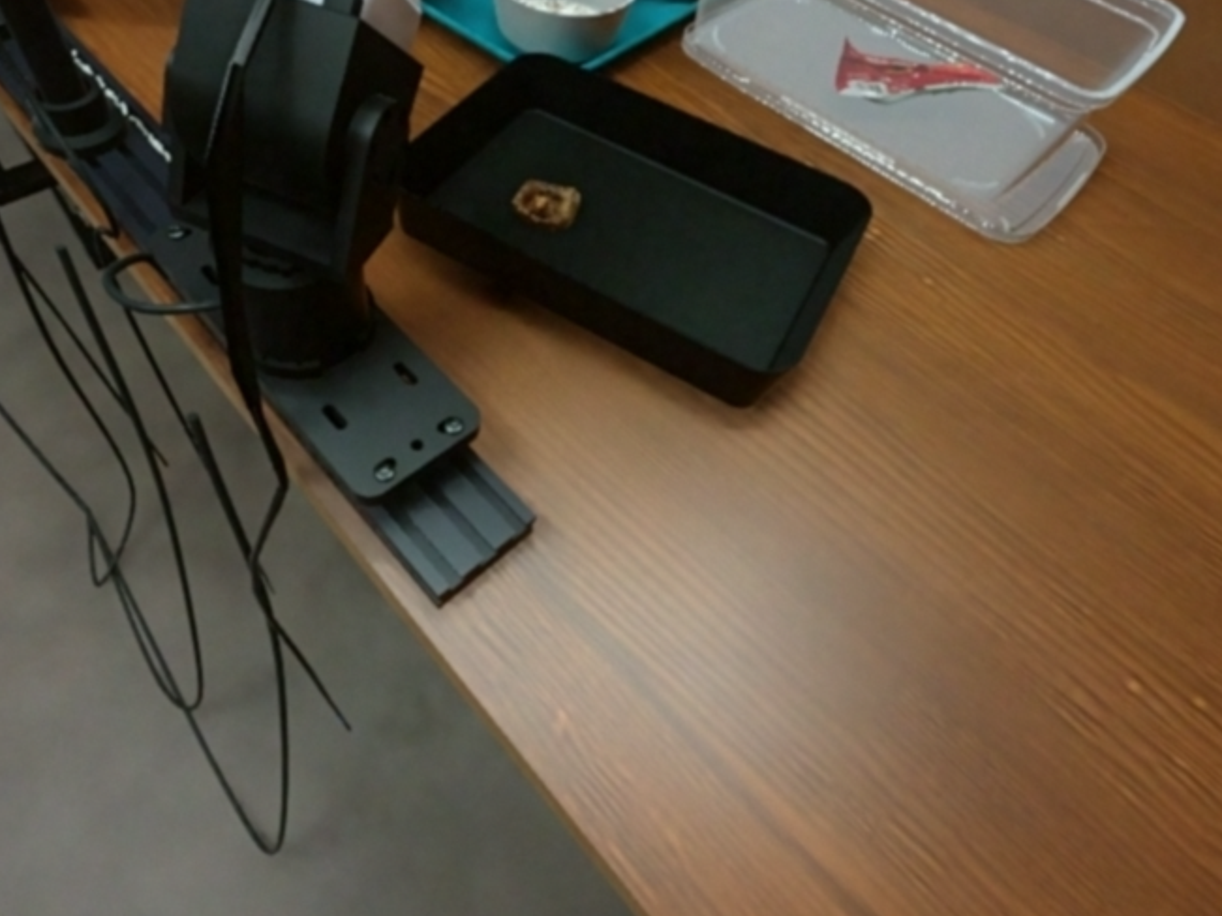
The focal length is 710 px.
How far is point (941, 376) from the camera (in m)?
0.44
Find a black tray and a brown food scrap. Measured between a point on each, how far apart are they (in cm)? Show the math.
Black tray: at (719, 222), depth ≈ 49.4 cm
Brown food scrap: at (541, 194), depth ≈ 48.0 cm
Gap in the image plane ≈ 12.6 cm
Depth gap = 49.4 - 48.0 = 1.4 cm
Distance = √(gap in the image plane² + depth gap²) = √(12.6² + 1.4²) = 12.7 cm
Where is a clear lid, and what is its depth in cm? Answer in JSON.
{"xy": [1046, 188], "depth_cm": 54.9}
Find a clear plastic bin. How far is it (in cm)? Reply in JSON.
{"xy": [1003, 15], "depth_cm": 58.1}
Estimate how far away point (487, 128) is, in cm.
51.0
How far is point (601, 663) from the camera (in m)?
0.32
